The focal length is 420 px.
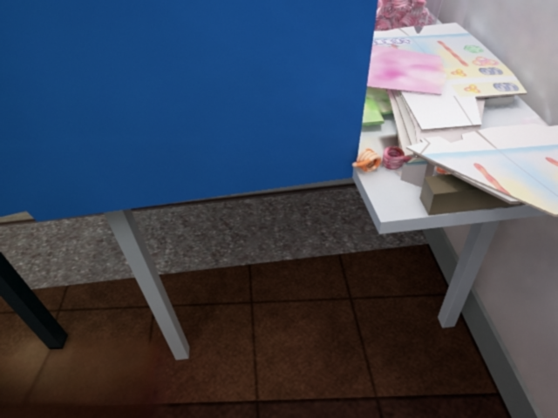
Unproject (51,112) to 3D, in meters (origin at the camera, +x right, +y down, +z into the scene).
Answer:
(-0.307, -0.130, 0.563)

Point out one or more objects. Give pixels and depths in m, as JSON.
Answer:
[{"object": "plum coiled toy", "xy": [395, 159], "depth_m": 0.665}, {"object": "orange coiled toy", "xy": [370, 156], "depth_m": 0.663}, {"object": "pink sheet", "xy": [417, 67], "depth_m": 0.831}]

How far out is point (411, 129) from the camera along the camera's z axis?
2.393 feet

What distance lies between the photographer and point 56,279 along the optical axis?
139.5 cm

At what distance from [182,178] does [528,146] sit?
1.740 feet

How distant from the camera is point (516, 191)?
523 millimetres

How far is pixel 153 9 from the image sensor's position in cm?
49.4

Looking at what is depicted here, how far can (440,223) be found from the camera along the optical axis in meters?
0.617

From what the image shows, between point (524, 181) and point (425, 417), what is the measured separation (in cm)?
71.6

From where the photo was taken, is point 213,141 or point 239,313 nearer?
point 213,141

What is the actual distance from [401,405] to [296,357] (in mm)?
290

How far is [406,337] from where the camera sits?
1165 mm

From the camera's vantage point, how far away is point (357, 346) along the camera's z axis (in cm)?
115.5

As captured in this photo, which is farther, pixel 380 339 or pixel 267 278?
pixel 267 278

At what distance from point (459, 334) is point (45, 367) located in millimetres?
1155

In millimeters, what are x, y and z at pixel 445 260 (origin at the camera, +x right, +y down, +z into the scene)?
(511, 159, 1279)

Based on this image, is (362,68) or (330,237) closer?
(362,68)

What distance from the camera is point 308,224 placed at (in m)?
1.505
